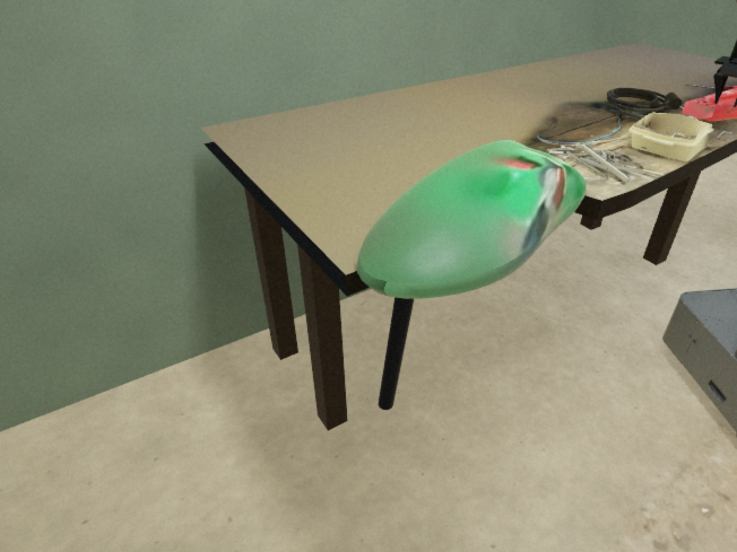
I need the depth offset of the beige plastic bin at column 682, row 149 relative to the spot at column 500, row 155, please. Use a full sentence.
The camera's distance to the beige plastic bin at column 682, row 149 is greater than its distance to the spot at column 500, row 155 by 6.2 inches.
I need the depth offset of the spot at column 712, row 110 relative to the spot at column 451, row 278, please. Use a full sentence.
The camera's distance to the spot at column 712, row 110 is greater than its distance to the spot at column 451, row 278 by 22.9 inches.
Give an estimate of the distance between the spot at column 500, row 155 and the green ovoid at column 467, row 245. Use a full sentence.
From the spot at column 500, row 155 to the green ovoid at column 467, row 245 it is 11.8 inches.
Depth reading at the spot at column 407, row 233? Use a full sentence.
The spot at column 407, row 233 is at a depth of 32.3 inches.
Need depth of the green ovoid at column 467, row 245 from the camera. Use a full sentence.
Seen from the camera, the green ovoid at column 467, row 245 lies at a depth of 31.6 inches.
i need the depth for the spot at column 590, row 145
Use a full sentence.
The spot at column 590, row 145 lies at roughly 47.9 inches from the camera.
